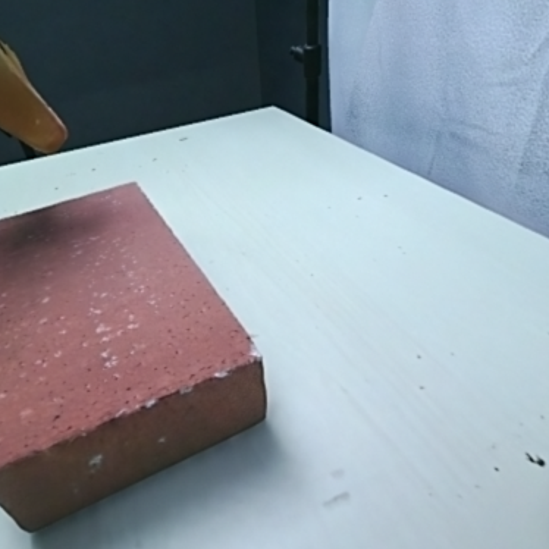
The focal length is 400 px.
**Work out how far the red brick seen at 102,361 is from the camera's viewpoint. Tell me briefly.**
17.1 cm, roughly.

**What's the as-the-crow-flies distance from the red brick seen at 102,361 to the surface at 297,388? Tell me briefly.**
approx 10.3 cm

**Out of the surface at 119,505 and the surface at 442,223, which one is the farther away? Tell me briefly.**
The surface at 442,223 is more distant.

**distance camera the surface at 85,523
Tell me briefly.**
The depth is 16.0 cm.

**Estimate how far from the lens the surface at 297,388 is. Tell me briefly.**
About 21.7 cm.

